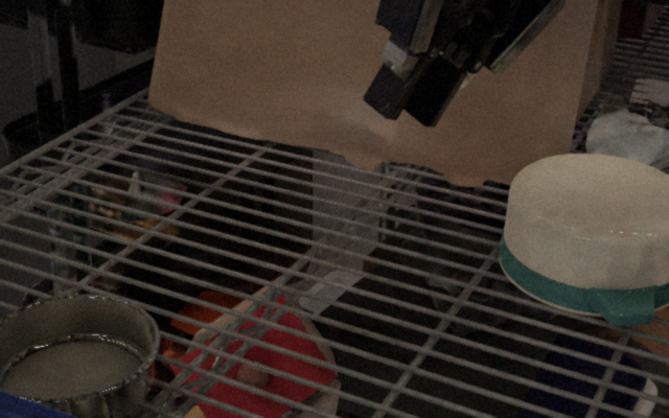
[request] Which one is less deep in the scene, pixel (325,286) or pixel (620,89)?
1) pixel (620,89) 2) pixel (325,286)
[reply] 1) pixel (620,89)
[request] Depth to pixel (175,33), please.
1) 1368 mm 2) 589 mm 3) 387 mm 4) 898 mm
[reply] 4) 898 mm
[request] Estimate the camera's range to pixel (607,400).
1) 1187 mm 2) 690 mm 3) 401 mm
[reply] 1) 1187 mm
[request] I'd like the distance from the camera to pixel (40,110).
1) 428 mm 2) 744 mm 3) 1294 mm 4) 246 mm
[reply] 3) 1294 mm
[request] So is pixel (79,311) further from the camera than 950 mm, would you say?
1) No 2) Yes
[reply] 1) No
